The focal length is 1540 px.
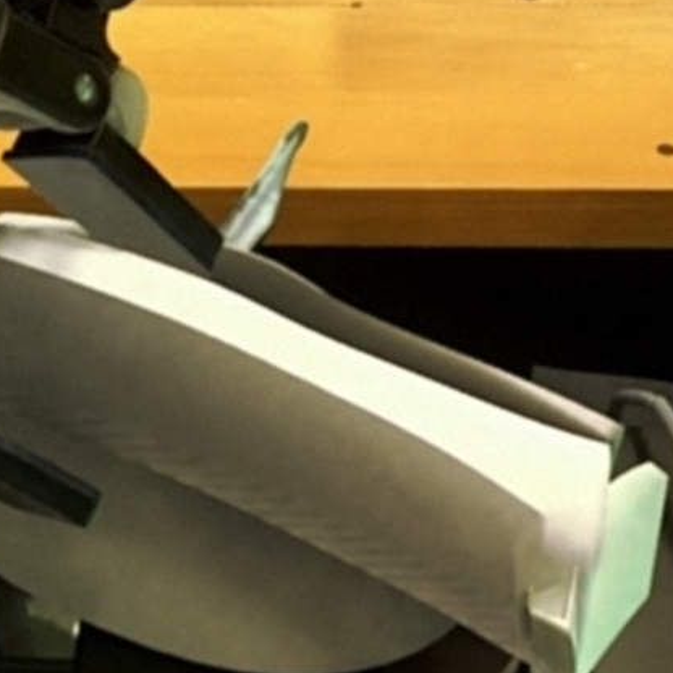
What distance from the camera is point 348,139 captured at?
602 mm

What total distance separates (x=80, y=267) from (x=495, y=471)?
6.9 centimetres

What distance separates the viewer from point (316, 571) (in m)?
0.281

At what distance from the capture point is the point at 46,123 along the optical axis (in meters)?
0.237

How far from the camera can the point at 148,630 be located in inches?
11.48

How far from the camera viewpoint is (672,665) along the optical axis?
43.3 centimetres

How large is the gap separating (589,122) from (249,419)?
41.1 centimetres

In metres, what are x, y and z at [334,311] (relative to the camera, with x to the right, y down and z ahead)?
(-0.001, -0.005, 0.285)

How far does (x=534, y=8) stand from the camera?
0.685 meters

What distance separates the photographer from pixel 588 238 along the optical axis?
1.949 feet

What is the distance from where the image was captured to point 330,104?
0.623 metres

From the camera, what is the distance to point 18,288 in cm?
23.3

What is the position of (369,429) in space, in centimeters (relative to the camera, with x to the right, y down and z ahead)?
(0.5, 1.3, 22.1)

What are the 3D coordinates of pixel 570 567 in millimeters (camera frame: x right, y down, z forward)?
(35, 35, 238)
